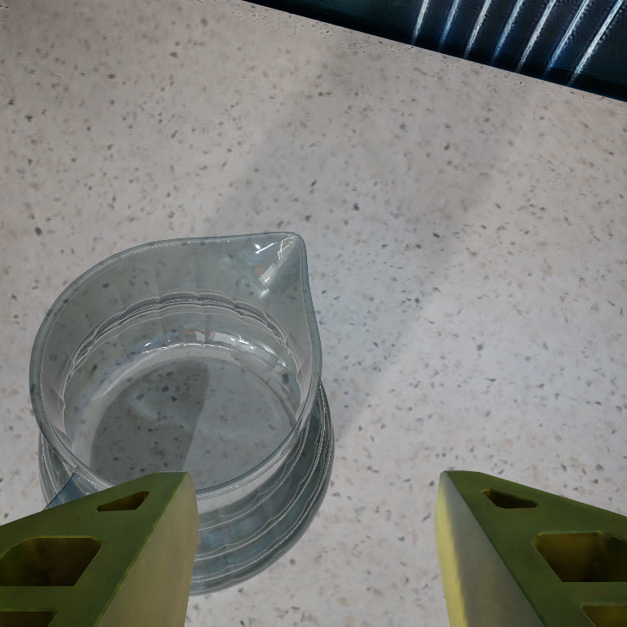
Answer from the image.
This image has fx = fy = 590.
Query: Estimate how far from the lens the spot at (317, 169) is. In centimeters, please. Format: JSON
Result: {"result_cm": 32.1}
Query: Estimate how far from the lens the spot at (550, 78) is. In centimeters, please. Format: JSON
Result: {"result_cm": 40.3}
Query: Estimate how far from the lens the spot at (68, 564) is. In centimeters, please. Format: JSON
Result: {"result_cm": 7.1}
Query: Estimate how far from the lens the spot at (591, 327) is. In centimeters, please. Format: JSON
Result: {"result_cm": 29.7}
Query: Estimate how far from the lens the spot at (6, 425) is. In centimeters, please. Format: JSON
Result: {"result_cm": 23.6}
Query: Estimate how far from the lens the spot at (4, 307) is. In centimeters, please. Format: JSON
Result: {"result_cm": 25.9}
